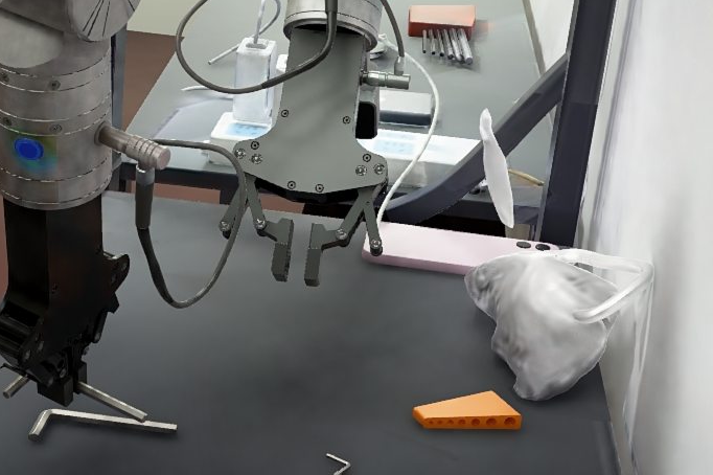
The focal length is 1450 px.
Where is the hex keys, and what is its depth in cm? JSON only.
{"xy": [422, 20], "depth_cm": 175.6}
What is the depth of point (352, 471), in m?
0.813
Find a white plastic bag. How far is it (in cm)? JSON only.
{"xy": [554, 306], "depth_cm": 92.0}
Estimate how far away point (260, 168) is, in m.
0.825
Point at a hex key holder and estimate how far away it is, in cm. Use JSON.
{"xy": [478, 410], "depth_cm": 87.3}
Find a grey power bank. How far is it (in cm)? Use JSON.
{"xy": [414, 104], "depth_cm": 143.8}
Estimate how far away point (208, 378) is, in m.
0.900
